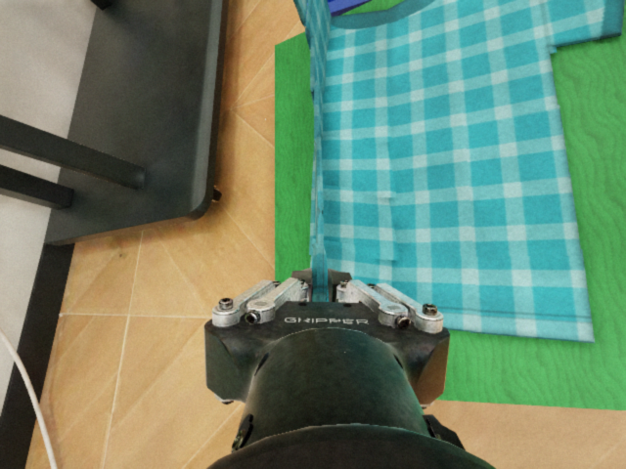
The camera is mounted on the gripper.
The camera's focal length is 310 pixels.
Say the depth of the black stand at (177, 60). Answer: 584 millimetres
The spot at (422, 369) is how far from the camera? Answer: 105 millimetres
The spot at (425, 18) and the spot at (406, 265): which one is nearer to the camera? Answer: the spot at (406, 265)
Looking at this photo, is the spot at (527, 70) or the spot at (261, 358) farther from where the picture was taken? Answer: the spot at (527, 70)
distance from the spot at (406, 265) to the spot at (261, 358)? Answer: 239 millimetres
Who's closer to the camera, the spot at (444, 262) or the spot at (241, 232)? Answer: the spot at (444, 262)
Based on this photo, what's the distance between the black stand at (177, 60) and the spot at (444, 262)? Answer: 591 millimetres
